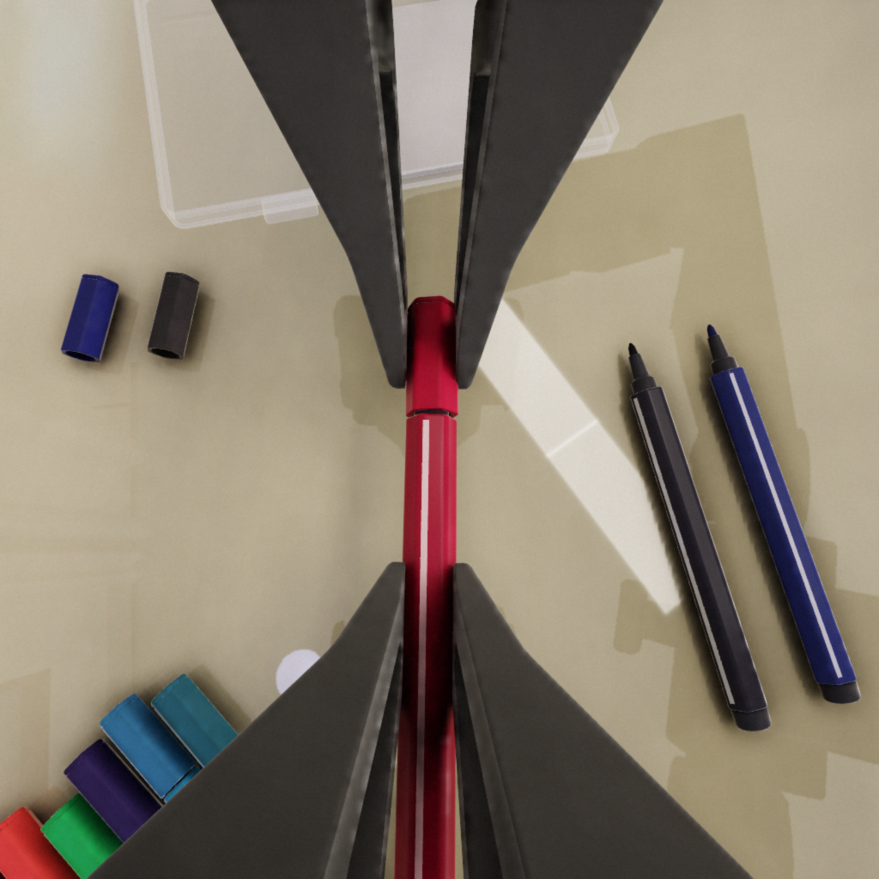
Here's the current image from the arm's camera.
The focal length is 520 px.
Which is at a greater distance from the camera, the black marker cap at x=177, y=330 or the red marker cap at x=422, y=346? The black marker cap
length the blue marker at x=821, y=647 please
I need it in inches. 4.7 in
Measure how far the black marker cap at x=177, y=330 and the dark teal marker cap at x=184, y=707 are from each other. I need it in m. 0.111 m
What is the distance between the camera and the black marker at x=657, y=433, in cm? 16.1 cm
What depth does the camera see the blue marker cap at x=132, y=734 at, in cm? 13.8 cm
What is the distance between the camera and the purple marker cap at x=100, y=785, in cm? 13.6 cm
